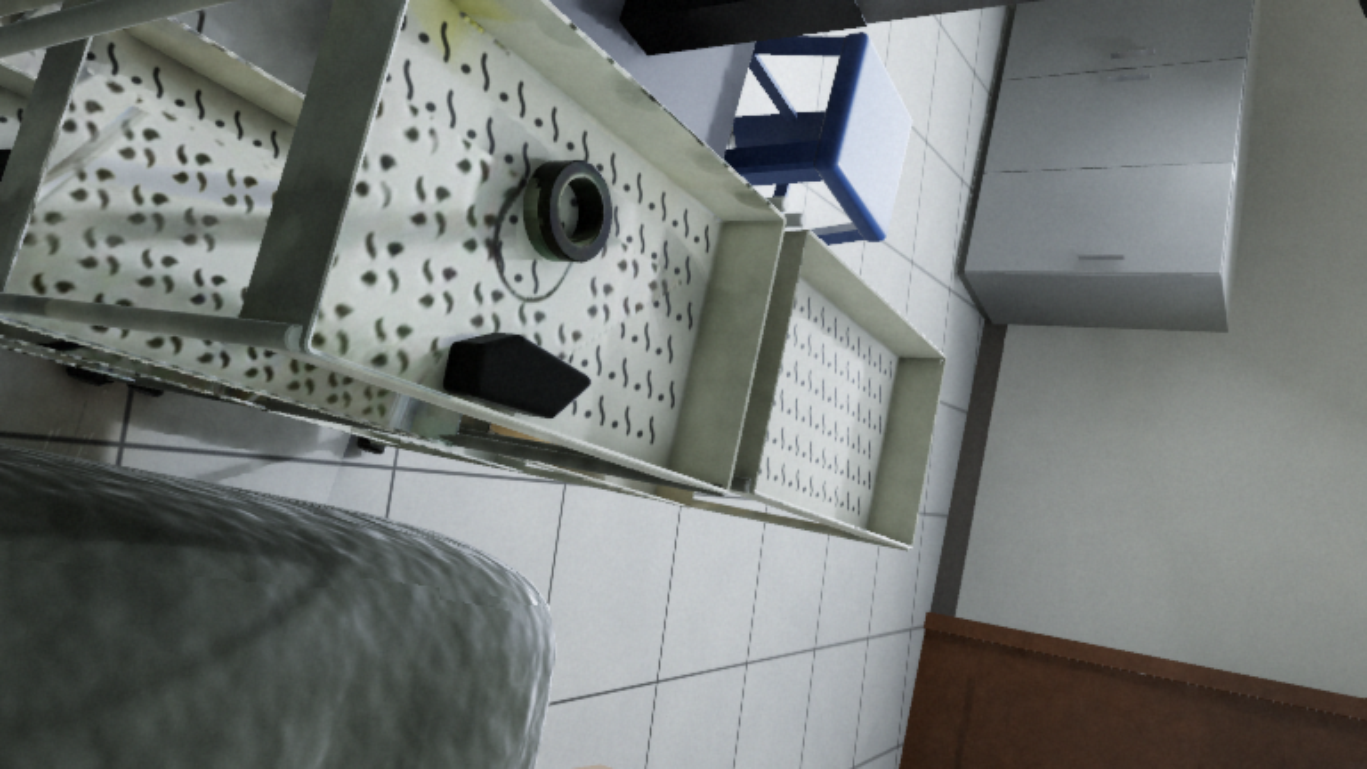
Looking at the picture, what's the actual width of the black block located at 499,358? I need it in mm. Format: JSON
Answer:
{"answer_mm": 37}
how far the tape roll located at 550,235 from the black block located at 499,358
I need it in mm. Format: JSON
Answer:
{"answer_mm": 76}
